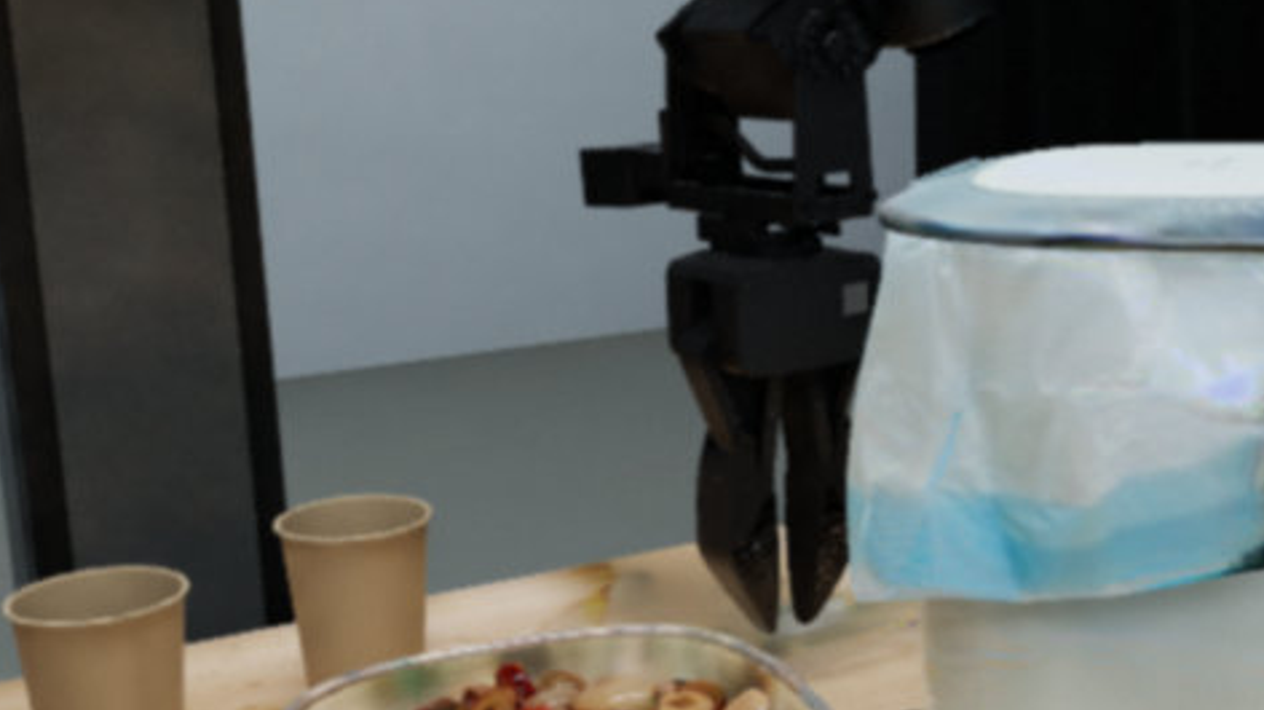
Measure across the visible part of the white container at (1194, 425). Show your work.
Physical span ≈ 9.8 cm
Edges: (1194, 251), (1194, 581)
Span in pixels = 581 − 251 = 330 px
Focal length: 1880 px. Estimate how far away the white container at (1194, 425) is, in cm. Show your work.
Distance from the camera = focal length × physical span / span in pixels = 1880 × 9.8 / 330 = 55.8 cm
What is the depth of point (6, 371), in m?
1.052
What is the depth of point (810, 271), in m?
0.802
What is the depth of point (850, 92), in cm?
78.2
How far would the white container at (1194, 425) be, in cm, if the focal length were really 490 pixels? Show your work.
Distance from the camera = focal length × physical span / span in pixels = 490 × 9.8 / 330 = 14.6 cm
